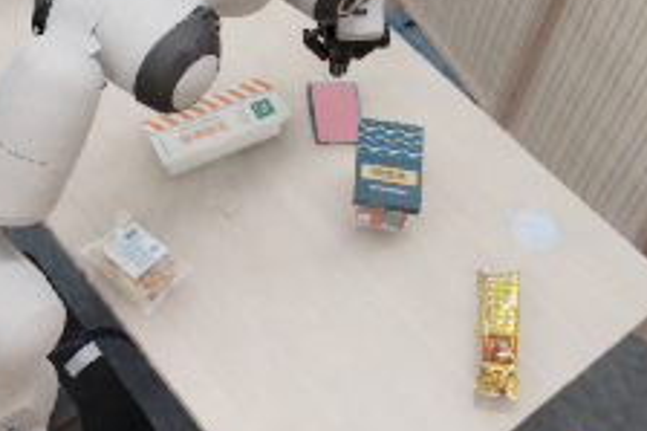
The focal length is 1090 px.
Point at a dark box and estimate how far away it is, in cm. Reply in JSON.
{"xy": [391, 180], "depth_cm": 156.6}
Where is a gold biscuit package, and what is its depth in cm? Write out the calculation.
Location: (492, 365)
Opposite edges: (496, 275), (496, 396)
Span in the image = 396 - 275 = 121 px
Actual span: about 17.4 cm
Depth = focal length * actual span / span in the image = 1090 * 17.4 / 121 = 156.7 cm
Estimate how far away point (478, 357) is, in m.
1.523
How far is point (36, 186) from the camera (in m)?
1.102
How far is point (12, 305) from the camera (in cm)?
113.6
